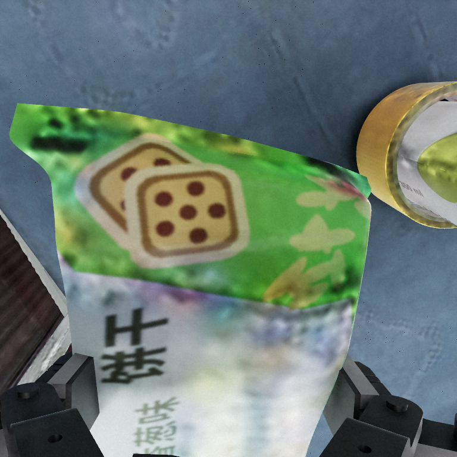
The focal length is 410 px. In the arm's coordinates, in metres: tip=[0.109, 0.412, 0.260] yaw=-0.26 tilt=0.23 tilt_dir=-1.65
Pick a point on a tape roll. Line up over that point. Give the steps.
Tape roll: at (399, 110)
Going straight down, the gripper lands at: (213, 222)
Offset right in the picture ≈ 0.112 m
Offset up in the picture ≈ 0.089 m
Picture right, in the arm's axes = (cos(yaw), sin(yaw)) = (cos(-0.26), sin(-0.26)) = (0.966, -0.257)
Picture up, in the arm's axes = (-sin(yaw), cos(yaw)) = (0.257, 0.966)
Move = offset right × picture right + offset up × picture up = 0.112 × (0.966, -0.257) + 0.089 × (0.257, 0.966) = (0.131, 0.057) m
Target = tip + move = (0.109, 0.412) + (0.131, 0.057) = (0.240, 0.469) m
Distance to move = √(0.131² + 0.057²) = 0.143 m
Lined up before moving (within 0.02 m)? 0.143 ≥ 0.02, so no
